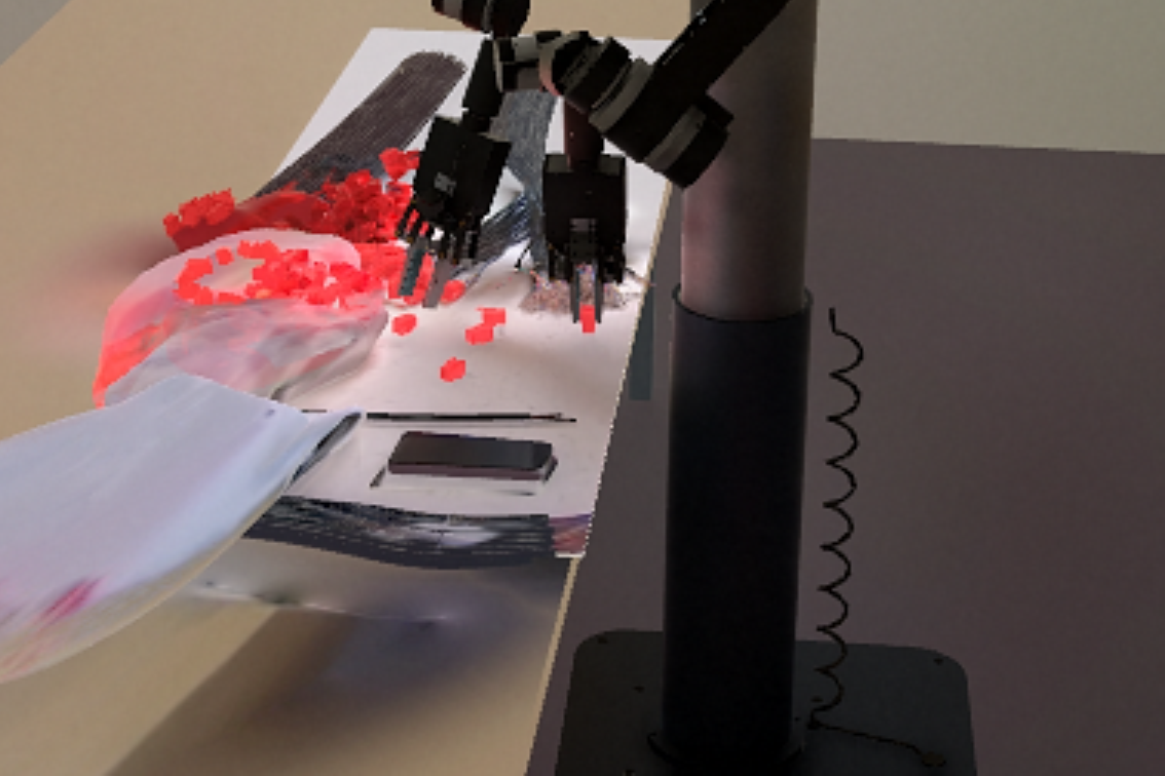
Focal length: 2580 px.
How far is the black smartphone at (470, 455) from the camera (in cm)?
274.5
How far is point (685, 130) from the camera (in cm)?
241.5
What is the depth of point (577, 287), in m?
2.997
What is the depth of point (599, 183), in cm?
288.9
